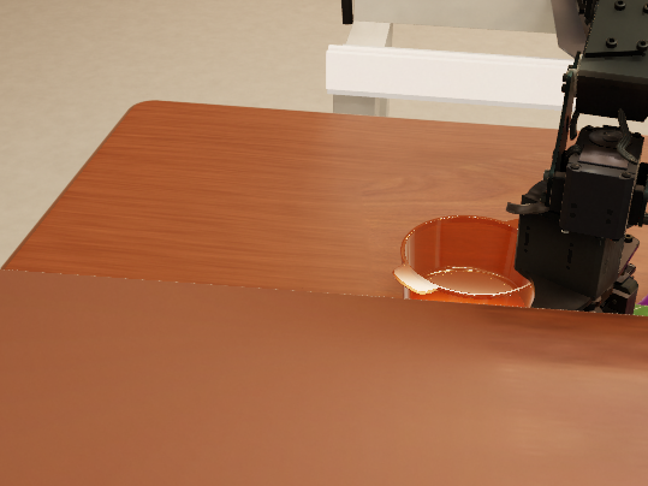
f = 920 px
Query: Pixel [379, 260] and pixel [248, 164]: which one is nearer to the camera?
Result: Pixel [379, 260].
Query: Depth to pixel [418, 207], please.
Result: 0.656 metres.
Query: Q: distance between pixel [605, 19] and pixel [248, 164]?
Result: 0.360 metres.
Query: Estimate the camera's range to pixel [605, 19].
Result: 0.400 metres.
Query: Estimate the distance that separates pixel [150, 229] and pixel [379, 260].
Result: 0.159 metres.
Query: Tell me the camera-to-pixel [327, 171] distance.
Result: 0.700 metres.
